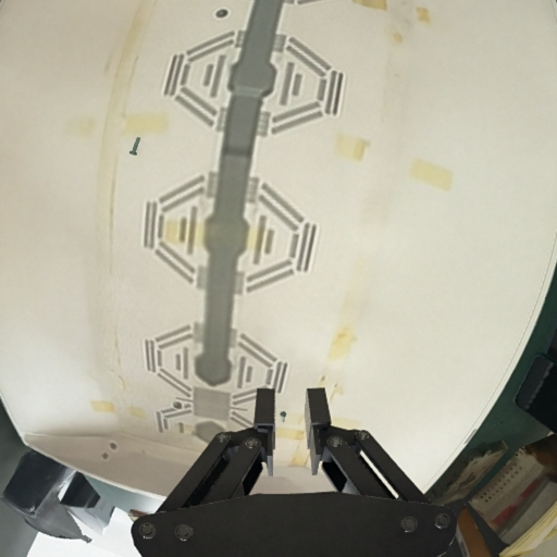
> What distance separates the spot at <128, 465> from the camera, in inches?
~7.0 in.
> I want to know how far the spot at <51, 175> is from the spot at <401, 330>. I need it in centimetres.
~22.7 cm.
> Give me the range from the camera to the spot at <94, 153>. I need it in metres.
~0.122 m.
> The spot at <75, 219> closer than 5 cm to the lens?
Nope.
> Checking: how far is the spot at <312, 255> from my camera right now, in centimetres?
~14.4 cm.
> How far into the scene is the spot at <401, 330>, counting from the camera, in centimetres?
~15.1 cm.
